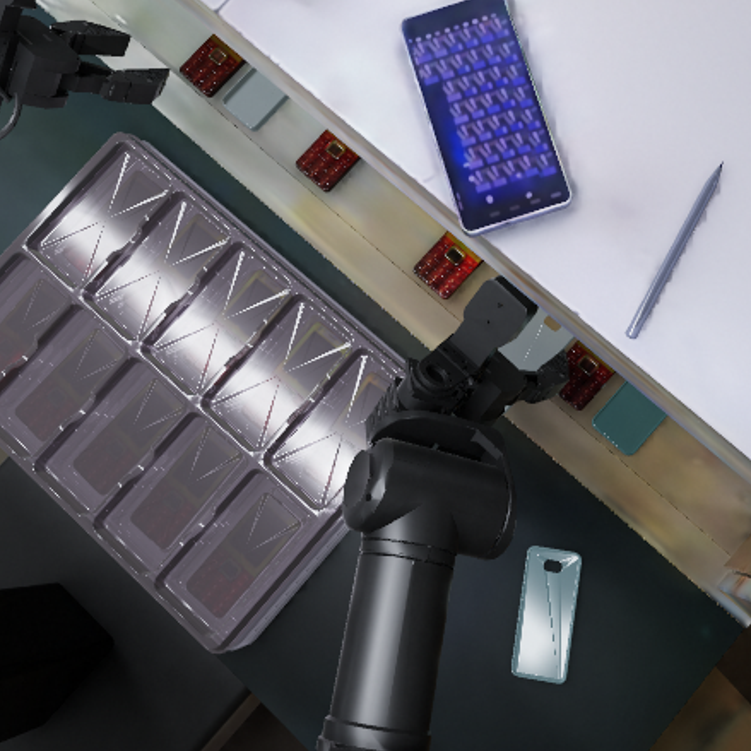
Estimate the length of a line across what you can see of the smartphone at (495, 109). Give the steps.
Real size ≈ 8.0 cm
Opposite edges: (431, 131), (538, 95)
Size in the image = √((538 - 431)² + (131 - 95)²) = 113 px
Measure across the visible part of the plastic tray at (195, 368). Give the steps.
Real size ≈ 49.2 cm
Opposite edges: (17, 238), (331, 531)
Size in the image = √((331 - 17)² + (531 - 238)²) = 429 px
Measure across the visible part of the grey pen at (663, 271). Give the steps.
Real size ≈ 14.2 cm
Opposite edges: (629, 337), (723, 161)
Size in the image = √((723 - 629)² + (337 - 161)²) = 200 px
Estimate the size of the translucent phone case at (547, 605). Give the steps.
Real size ≈ 13.9 cm
Opposite edges: (537, 680), (556, 549)
Size in the image = √((556 - 537)² + (680 - 549)²) = 132 px
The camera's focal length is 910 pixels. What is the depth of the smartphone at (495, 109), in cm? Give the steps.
Distance = focal length × real size / size in the image = 910 × 8.0 / 113 = 64.4 cm
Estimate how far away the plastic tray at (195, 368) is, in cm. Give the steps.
Distance = focal length × real size / size in the image = 910 × 49.2 / 429 = 104.4 cm
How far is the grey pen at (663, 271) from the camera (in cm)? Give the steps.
Distance = focal length × real size / size in the image = 910 × 14.2 / 200 = 64.6 cm
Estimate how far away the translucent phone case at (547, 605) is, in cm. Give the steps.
Distance = focal length × real size / size in the image = 910 × 13.9 / 132 = 95.8 cm
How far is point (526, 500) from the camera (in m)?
1.01
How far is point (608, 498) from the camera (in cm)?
100.3
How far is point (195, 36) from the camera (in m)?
1.15
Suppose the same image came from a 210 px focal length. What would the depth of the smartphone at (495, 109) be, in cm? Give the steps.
Distance = focal length × real size / size in the image = 210 × 8.0 / 113 = 14.9 cm
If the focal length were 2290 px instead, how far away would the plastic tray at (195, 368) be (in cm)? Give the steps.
Distance = focal length × real size / size in the image = 2290 × 49.2 / 429 = 262.6 cm
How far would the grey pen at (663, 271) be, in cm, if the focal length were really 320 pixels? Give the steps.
Distance = focal length × real size / size in the image = 320 × 14.2 / 200 = 22.7 cm
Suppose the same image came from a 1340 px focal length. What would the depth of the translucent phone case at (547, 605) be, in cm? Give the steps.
Distance = focal length × real size / size in the image = 1340 × 13.9 / 132 = 141.1 cm
